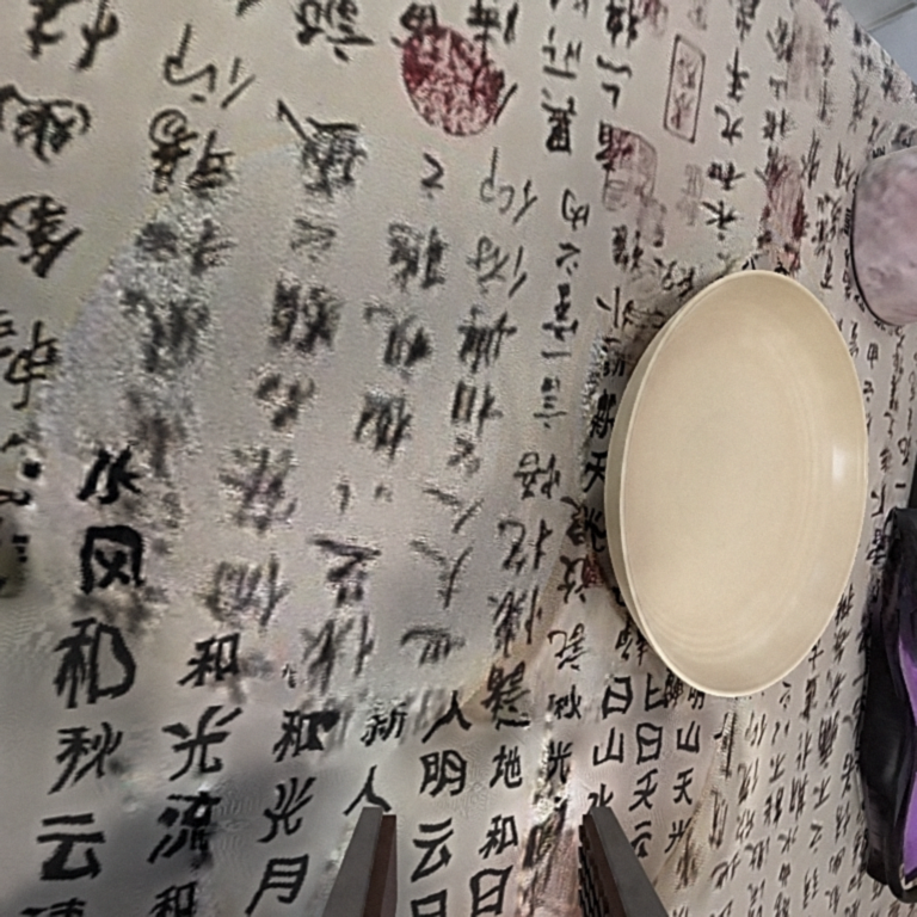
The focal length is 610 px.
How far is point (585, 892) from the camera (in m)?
0.125
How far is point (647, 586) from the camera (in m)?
0.277
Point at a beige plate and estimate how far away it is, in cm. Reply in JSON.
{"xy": [770, 363], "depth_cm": 32.0}
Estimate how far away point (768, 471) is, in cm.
32.6
